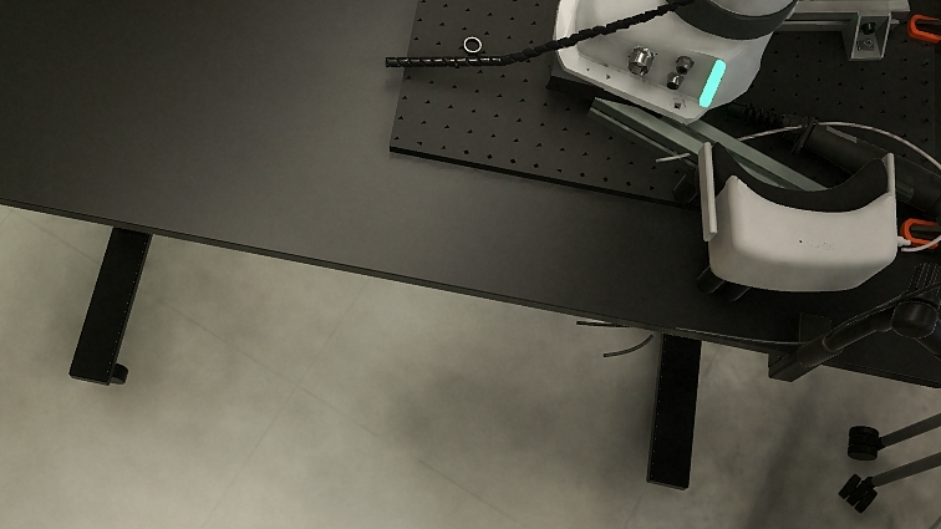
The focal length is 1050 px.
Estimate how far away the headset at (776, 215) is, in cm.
99.1
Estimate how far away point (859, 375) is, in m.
1.92
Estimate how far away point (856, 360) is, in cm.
110.4
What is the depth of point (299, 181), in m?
1.12
